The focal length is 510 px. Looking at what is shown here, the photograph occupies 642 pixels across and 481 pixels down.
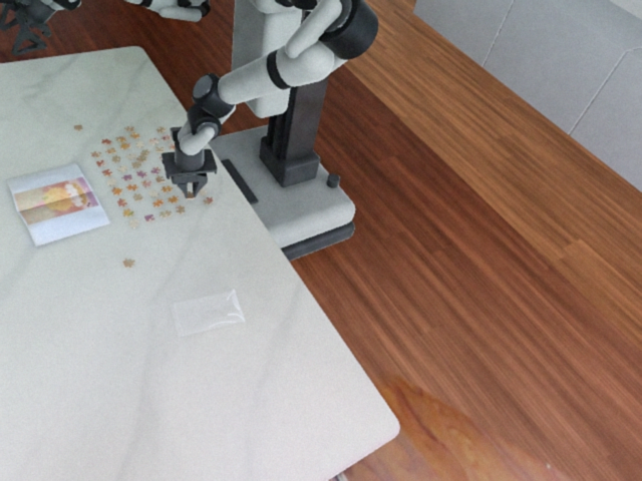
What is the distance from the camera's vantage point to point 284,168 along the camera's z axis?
148.8cm

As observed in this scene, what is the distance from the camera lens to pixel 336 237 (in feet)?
5.25

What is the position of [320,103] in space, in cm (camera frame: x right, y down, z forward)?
(-0.1, -37.9, 140.0)

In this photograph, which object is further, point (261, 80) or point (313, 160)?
point (313, 160)

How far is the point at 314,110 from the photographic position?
1.41 meters

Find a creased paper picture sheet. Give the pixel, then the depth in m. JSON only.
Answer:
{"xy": [50, 204], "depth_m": 1.068}

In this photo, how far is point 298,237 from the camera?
4.874 ft

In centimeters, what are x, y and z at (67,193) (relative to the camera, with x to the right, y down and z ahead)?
(-54.9, -10.1, 109.5)

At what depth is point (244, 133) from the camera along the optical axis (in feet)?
5.50

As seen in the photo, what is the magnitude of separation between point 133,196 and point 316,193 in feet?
1.94

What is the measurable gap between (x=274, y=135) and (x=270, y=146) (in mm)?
64

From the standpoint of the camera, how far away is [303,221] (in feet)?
4.85

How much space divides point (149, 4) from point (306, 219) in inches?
27.69

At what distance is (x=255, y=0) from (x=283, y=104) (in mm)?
287

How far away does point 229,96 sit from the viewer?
88.8cm

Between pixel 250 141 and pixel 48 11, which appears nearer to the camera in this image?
pixel 48 11

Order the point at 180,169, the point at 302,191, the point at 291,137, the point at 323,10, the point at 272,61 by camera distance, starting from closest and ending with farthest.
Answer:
the point at 323,10, the point at 272,61, the point at 180,169, the point at 291,137, the point at 302,191

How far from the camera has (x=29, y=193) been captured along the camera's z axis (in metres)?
1.07
